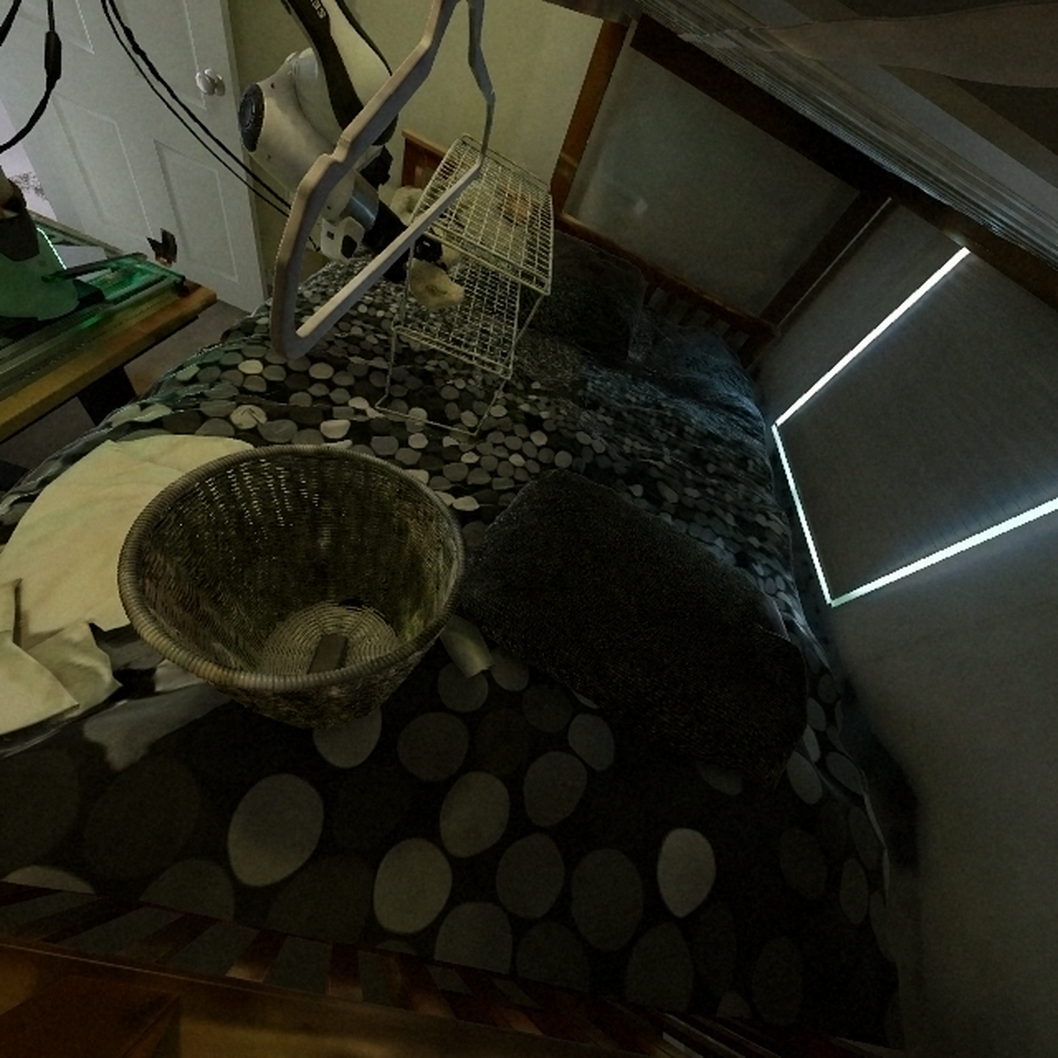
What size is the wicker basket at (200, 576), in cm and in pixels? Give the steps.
Real span ~ 28.4 cm
Edges: (163, 489), (426, 651)
Apparent span = sqrt((426 - 163)**2 + (651 - 489)**2) = 309 px
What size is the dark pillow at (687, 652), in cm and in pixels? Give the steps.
Real span ~ 59.0 cm
Edges: (493, 522), (805, 731)
Apparent span = sqrt((805 - 493)**2 + (731 - 522)**2) = 376 px
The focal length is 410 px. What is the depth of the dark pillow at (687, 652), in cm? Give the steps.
Distance from the camera = focal length * real span / apparent span = 410 * 59.0 / 376 = 64.3 cm
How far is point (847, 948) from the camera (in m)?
0.588
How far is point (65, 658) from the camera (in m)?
0.446
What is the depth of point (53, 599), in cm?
48.5
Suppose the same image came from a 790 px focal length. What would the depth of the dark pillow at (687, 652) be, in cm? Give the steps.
Distance from the camera = focal length * real span / apparent span = 790 * 59.0 / 376 = 124.0 cm
